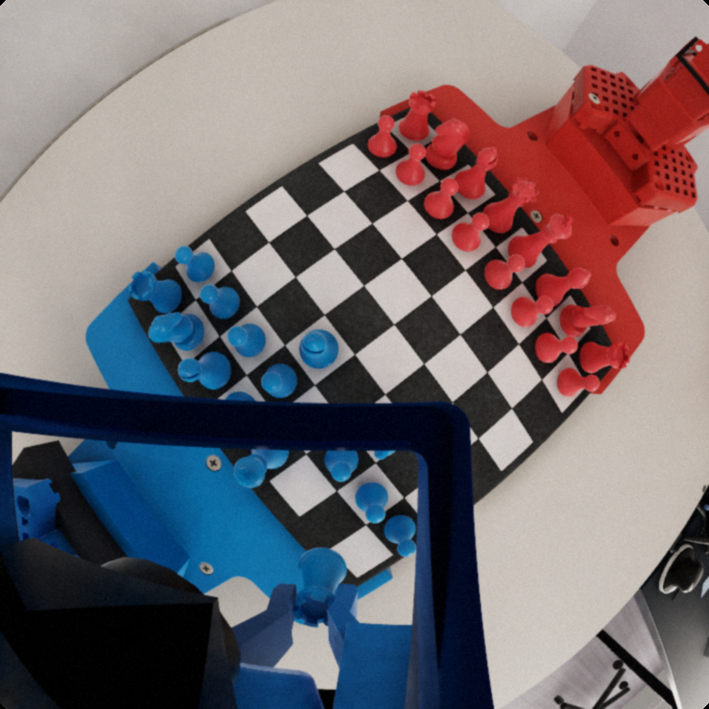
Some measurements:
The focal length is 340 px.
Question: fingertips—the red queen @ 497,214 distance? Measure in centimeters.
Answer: 16.4 centimeters

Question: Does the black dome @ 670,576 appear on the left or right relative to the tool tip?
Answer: Right

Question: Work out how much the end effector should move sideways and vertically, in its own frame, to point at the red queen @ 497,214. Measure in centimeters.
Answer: Right: 7.0 centimeters; up: 13.8 centimeters

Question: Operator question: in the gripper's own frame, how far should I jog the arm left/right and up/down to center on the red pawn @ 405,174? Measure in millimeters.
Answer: Right: 27 millimeters; up: 157 millimeters

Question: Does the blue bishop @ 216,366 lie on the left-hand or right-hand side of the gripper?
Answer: Left

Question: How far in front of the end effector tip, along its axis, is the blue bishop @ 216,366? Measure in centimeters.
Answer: 5.0 centimeters

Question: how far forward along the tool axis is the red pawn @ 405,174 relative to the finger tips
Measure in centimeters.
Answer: 5.8 centimeters

